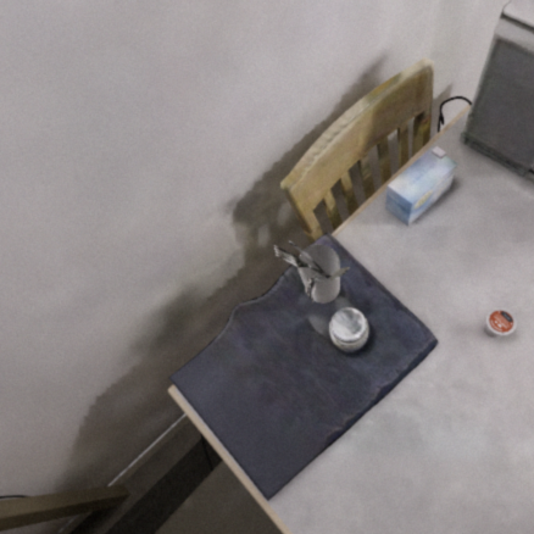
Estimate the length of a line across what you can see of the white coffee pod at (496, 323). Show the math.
Real size ≈ 5.3 cm
Edge pixels: (485, 323), (516, 323)
Size in the image = 516 - 485 = 31 px
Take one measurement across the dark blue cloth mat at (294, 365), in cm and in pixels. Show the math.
Real size ≈ 42.7 cm
Edge pixels: (216, 435), (383, 286)
Size in the image = √((383 - 216)² + (435 - 286)²) = 224 px
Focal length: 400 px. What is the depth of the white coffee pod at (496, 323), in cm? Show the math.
Depth = focal length × real size / size in the image = 400 × 5.3 / 31 = 68.4 cm
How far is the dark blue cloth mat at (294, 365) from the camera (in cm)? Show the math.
Depth = focal length × real size / size in the image = 400 × 42.7 / 224 = 76.2 cm
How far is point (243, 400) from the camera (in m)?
0.745
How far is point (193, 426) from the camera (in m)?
1.486
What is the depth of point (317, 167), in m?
0.788
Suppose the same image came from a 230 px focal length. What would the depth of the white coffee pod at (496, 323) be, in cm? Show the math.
Depth = focal length × real size / size in the image = 230 × 5.3 / 31 = 39.3 cm
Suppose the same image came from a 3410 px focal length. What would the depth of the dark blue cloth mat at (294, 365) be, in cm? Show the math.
Depth = focal length × real size / size in the image = 3410 × 42.7 / 224 = 650.0 cm
